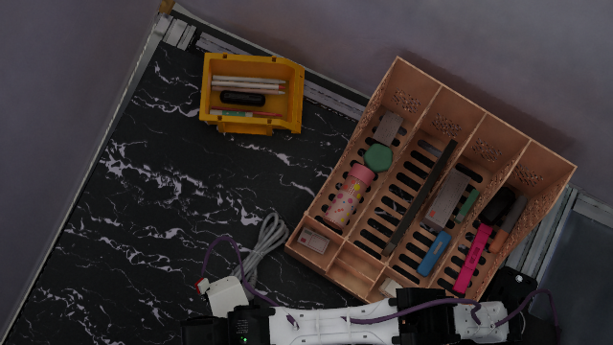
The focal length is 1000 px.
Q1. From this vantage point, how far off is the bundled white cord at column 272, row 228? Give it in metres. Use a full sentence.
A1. Relative to the camera, the bundled white cord at column 272, row 228 sits at a depth of 1.75 metres.

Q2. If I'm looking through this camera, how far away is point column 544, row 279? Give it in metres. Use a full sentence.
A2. Relative to the camera, point column 544, row 279 sits at a depth of 1.78 metres.

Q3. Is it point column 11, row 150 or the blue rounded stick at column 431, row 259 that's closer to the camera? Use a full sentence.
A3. Between point column 11, row 150 and the blue rounded stick at column 431, row 259, the one closer to the camera is point column 11, row 150.

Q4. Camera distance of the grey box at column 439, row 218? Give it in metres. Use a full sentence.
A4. The grey box at column 439, row 218 is at a depth of 1.74 metres.

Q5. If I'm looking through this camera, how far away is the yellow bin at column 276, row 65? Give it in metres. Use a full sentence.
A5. The yellow bin at column 276, row 65 lies at roughly 1.77 metres from the camera.

